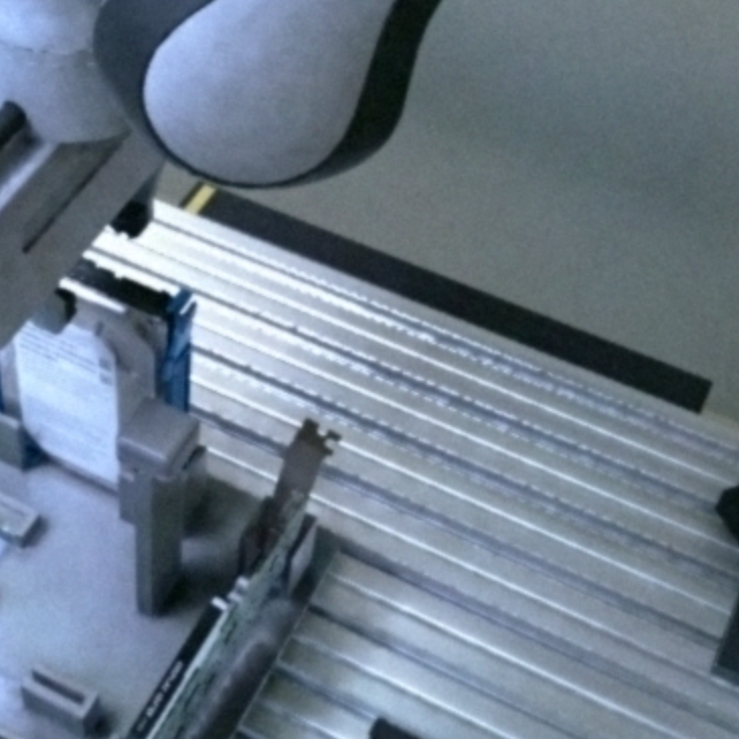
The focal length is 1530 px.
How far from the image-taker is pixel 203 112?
0.458 metres

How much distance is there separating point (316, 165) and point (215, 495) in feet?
1.226

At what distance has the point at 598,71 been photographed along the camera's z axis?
1.673m

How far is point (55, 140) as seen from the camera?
59.0 centimetres

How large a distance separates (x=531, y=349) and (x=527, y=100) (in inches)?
34.41

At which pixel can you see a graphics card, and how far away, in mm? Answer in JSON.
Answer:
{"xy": [298, 466], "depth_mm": 717}

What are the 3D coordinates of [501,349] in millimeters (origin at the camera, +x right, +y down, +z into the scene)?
(77, -12, 918)

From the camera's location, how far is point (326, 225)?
2024 mm

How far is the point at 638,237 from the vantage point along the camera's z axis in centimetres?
181.2

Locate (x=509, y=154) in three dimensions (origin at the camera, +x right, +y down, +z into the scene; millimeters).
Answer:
(163, -252, 1807)

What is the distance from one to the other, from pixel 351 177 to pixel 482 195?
179 millimetres

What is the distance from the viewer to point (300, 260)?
951mm

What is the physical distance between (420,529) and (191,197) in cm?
28.6

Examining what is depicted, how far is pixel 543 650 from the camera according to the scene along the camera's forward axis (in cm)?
78.9

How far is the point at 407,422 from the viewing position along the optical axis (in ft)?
2.874
